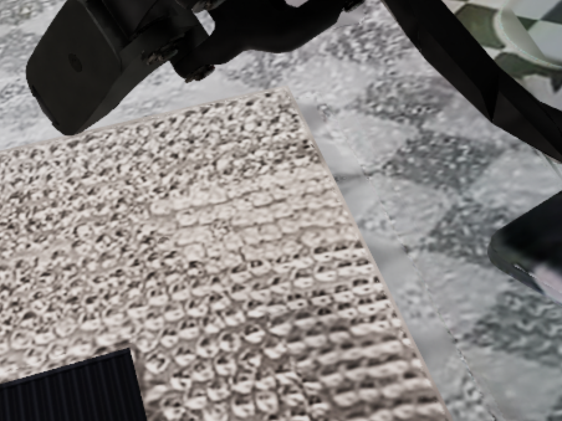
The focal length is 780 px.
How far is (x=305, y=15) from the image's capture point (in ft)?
0.48

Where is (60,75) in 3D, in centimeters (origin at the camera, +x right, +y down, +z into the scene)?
(-5.0, -3.1, 16.9)

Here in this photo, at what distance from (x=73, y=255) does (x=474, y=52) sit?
0.18 metres

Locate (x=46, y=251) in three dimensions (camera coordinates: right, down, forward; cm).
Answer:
(-7.8, 1.4, 25.2)

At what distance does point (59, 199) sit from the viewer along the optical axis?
0.27 metres

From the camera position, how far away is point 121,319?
0.24m

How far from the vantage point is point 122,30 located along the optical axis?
14.8cm

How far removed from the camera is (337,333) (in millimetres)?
239

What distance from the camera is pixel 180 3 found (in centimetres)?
12.8

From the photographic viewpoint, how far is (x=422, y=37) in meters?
0.10

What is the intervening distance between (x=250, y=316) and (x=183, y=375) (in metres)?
0.03

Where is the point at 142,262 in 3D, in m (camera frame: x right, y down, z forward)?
(-0.045, 0.017, 0.251)

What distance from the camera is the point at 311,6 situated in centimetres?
14.8

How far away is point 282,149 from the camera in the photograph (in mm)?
286
